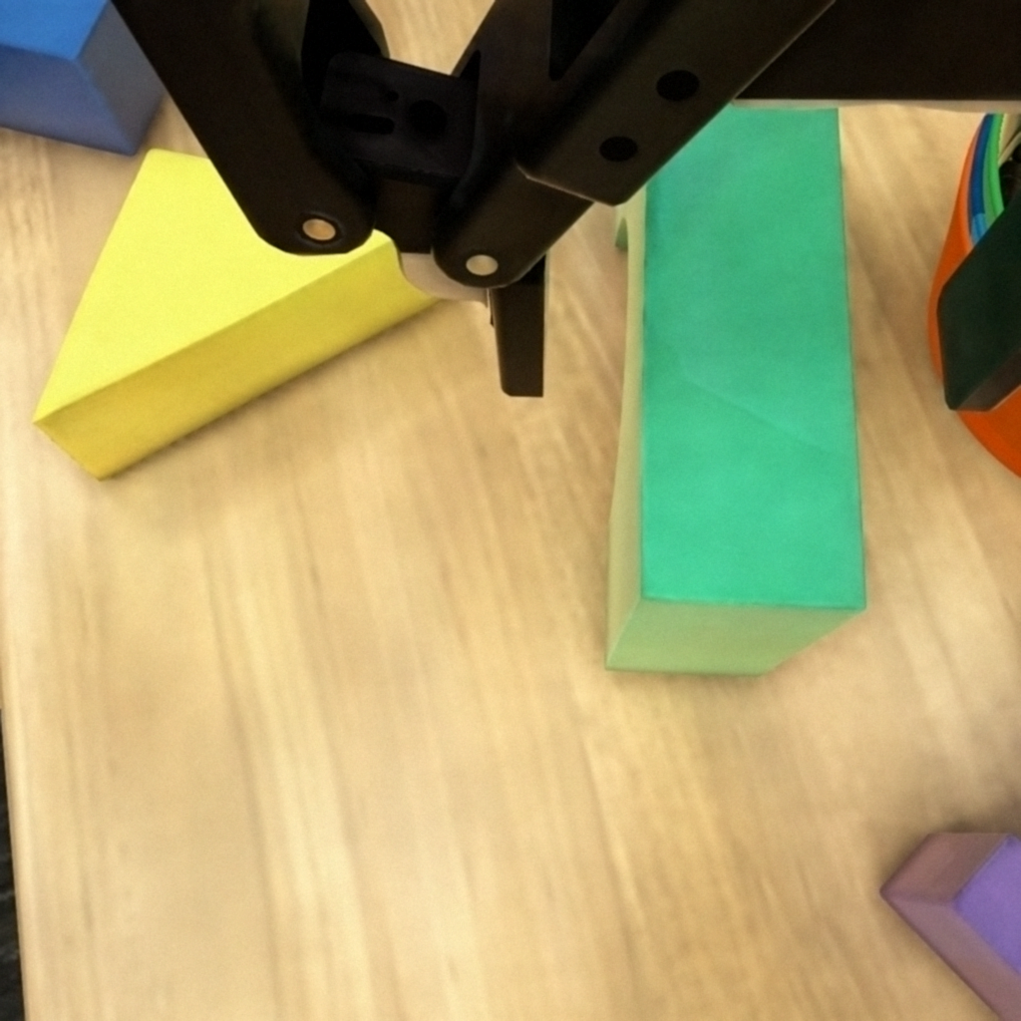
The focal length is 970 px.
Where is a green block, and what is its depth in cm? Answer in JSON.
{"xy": [761, 585], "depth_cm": 15.7}
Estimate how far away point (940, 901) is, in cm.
18.1
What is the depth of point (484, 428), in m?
0.248
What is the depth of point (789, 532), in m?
0.160
